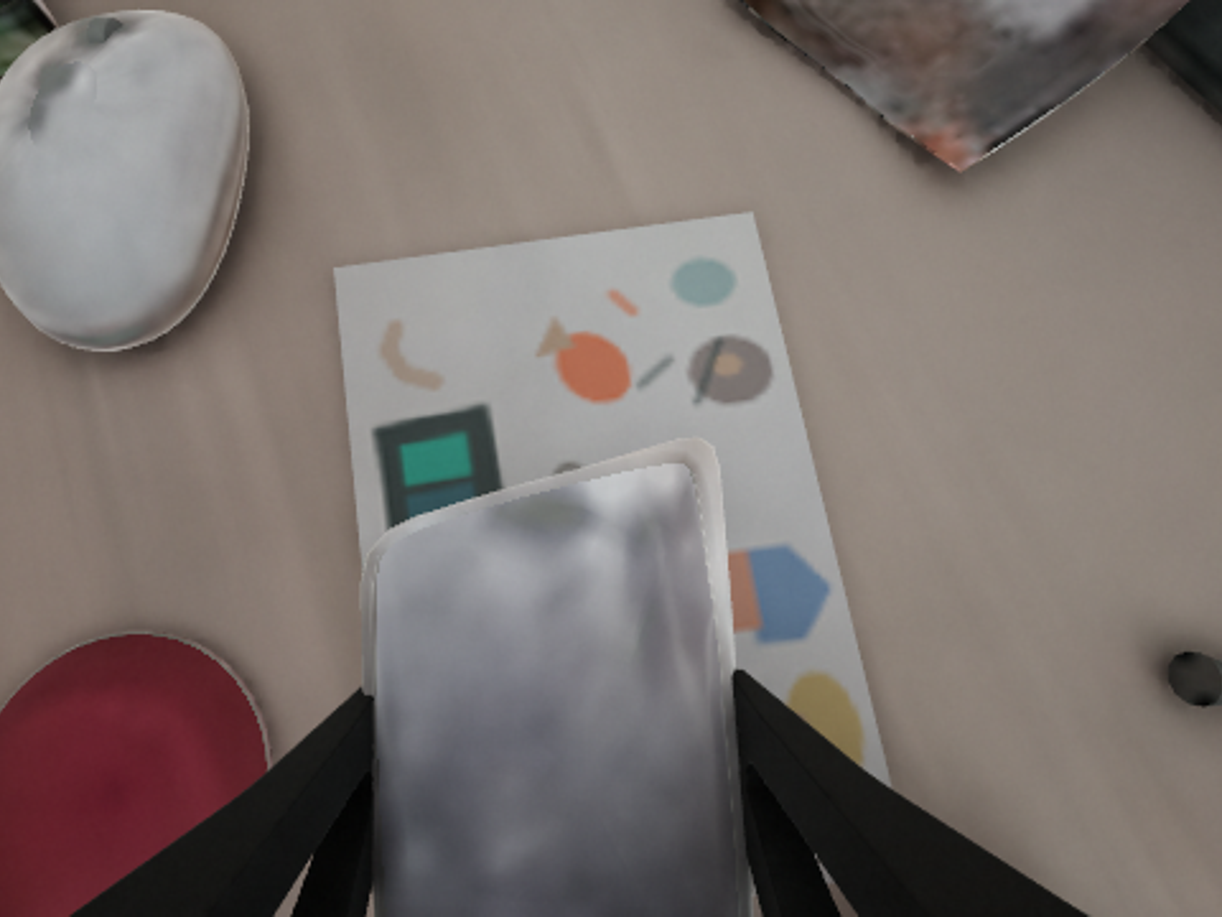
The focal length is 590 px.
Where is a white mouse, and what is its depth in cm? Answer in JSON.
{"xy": [110, 192], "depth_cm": 17.9}
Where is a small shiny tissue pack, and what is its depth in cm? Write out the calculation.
Pixel: (497, 760)
Edges: (364, 694), (730, 676)
Size in the image = sqrt((730 - 364)**2 + (694 - 676)**2) = 366 px
Real size ~ 6.0 cm
Distance = focal length * real size / size in the image = 590 * 6.0 / 366 = 9.7 cm
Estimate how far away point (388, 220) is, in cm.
21.6
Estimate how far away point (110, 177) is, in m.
0.18
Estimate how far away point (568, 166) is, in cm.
22.0
